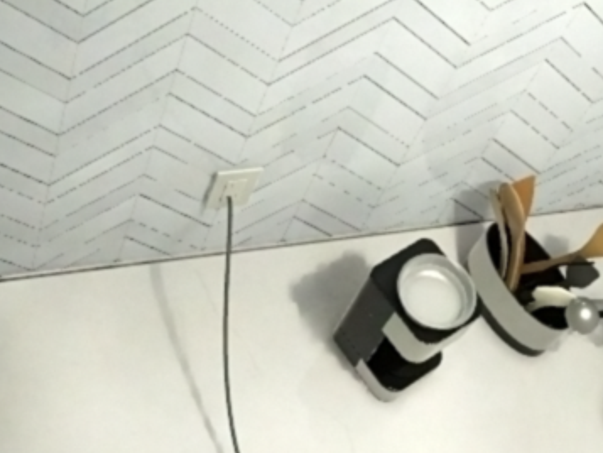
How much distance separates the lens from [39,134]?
220.7 cm

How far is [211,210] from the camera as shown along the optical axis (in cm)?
256.9

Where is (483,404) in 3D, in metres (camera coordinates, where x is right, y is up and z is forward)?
(0.316, -0.309, 2.707)

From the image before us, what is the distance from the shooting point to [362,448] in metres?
2.613

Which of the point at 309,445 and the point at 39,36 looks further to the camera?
the point at 309,445

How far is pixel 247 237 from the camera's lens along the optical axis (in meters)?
2.701

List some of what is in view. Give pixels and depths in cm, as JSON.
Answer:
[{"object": "round white dish", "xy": [426, 286], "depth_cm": 248.4}, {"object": "utensil holder", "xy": [526, 272], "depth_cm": 276.5}]

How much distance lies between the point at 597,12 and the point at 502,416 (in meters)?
0.766

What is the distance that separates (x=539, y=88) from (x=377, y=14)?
0.429 meters

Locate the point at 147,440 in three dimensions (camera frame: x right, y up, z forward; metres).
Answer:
(-0.250, -0.348, 2.528)

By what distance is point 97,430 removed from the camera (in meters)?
2.515

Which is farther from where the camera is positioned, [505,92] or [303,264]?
[303,264]

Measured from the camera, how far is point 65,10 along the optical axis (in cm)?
194.9

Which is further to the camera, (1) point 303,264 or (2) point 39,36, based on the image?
(1) point 303,264

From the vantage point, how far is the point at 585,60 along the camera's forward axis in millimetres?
2420

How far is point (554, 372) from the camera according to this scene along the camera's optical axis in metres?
2.770

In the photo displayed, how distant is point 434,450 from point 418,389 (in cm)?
11.1

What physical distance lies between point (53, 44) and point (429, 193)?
3.010 ft
